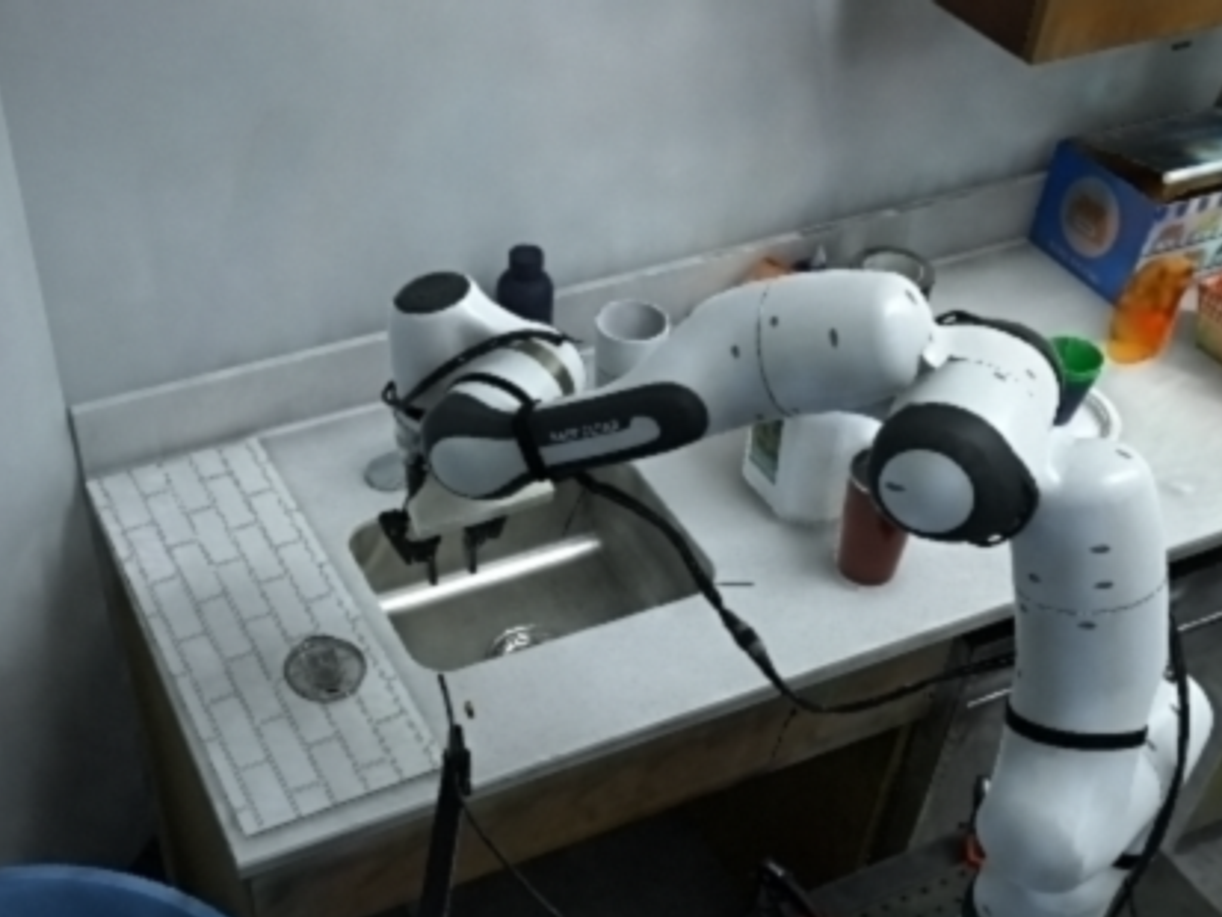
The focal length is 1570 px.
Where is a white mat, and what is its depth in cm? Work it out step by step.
Pixel: (235, 569)
Opposite edges: (168, 668), (344, 588)
Apparent size = sqrt((344 - 168)**2 + (668 - 588)**2) = 193 px
Real size ~ 22.0 cm
Distance = focal length * real size / apparent size = 1570 * 22.0 / 193 = 179.0 cm
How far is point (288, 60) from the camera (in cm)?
168.2
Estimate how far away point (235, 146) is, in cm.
172.2
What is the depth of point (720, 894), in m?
2.546
